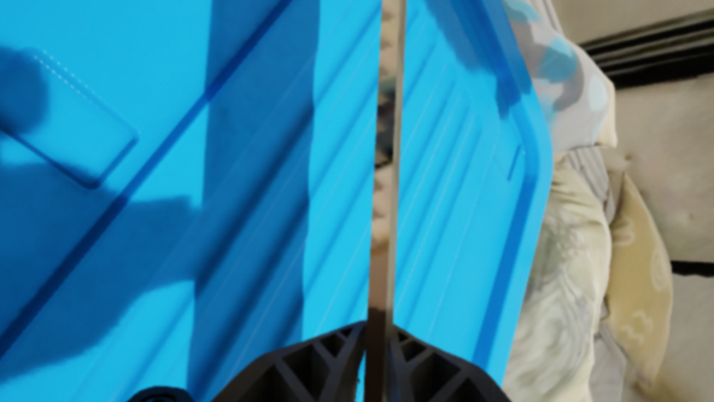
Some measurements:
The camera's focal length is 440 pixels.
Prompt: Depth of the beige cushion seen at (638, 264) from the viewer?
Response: 40.6 inches

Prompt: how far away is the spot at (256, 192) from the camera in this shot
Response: 8.9 inches

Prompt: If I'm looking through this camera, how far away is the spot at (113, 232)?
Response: 6.9 inches

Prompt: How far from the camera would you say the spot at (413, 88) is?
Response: 12.9 inches

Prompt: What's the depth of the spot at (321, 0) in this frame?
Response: 10.2 inches

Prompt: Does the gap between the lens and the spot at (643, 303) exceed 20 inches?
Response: yes

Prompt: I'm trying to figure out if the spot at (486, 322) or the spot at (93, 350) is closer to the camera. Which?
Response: the spot at (93, 350)

